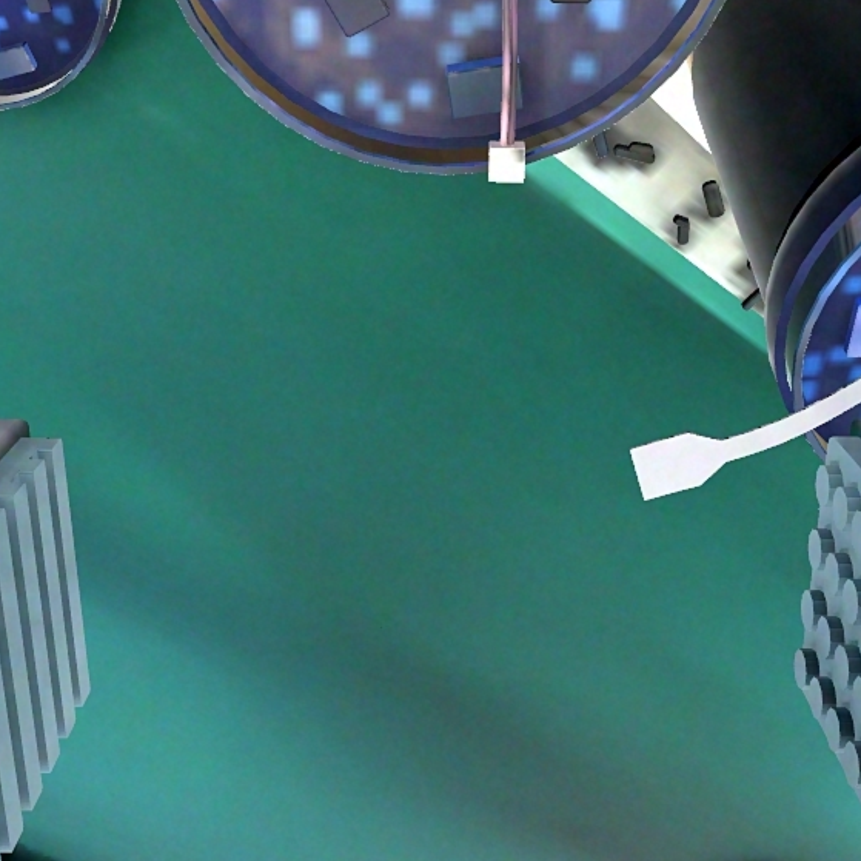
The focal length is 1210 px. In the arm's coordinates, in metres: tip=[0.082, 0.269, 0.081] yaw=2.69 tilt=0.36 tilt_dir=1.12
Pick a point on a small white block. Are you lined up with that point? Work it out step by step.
Small white block: at (504, 153)
Where the gripper would land: (438, 173)
Offset right in the picture ~ 0.008 m
Offset up in the picture ~ 0.004 m
Picture right, in the arm's axes = (cos(yaw), sin(yaw)) = (cos(2.69), sin(2.69)) = (-0.900, 0.436)
Picture up, in the arm's axes = (-sin(yaw), cos(yaw)) = (-0.436, -0.900)
Move = offset right * picture right + offset up * picture up = 0.008 * (-0.900, 0.436) + 0.004 * (-0.436, -0.900) = (-0.009, 0.000) m
New position = tip + move = (0.082, 0.269) + (-0.009, 0.000) = (0.073, 0.269) m
Length of the move = sqrt((-0.009)**2 + 0.000**2) = 0.009 m
Lined up (within 0.02 m)? 0.009 < 0.02, so yes
